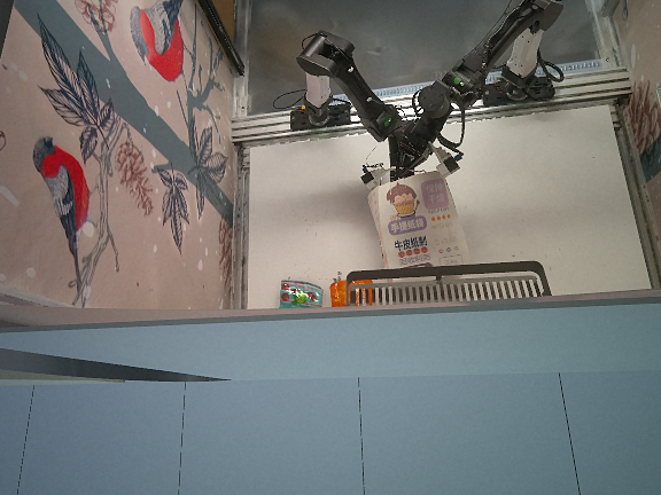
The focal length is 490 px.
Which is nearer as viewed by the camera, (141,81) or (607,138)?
(141,81)

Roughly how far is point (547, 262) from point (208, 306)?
0.94 meters

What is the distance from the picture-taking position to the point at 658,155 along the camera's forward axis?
4.516 feet

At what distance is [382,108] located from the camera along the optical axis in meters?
1.30

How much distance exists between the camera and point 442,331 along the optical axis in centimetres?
57.0

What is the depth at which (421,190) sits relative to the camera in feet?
4.21

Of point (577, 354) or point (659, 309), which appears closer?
point (659, 309)

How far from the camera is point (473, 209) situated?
1451 mm

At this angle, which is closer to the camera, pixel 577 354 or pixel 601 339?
pixel 601 339

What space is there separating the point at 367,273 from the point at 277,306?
1.547 ft

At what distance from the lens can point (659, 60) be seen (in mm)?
1338

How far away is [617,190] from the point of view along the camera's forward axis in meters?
1.41

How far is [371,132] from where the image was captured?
134.3 cm

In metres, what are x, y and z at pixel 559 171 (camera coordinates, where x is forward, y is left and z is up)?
(1.447, -0.659, 0.220)

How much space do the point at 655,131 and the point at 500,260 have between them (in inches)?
21.19

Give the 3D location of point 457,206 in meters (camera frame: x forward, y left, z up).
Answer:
(1.461, -0.372, 0.120)

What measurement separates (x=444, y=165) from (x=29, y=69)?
2.794 ft

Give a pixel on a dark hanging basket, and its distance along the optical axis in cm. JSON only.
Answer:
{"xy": [498, 267], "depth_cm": 103.1}
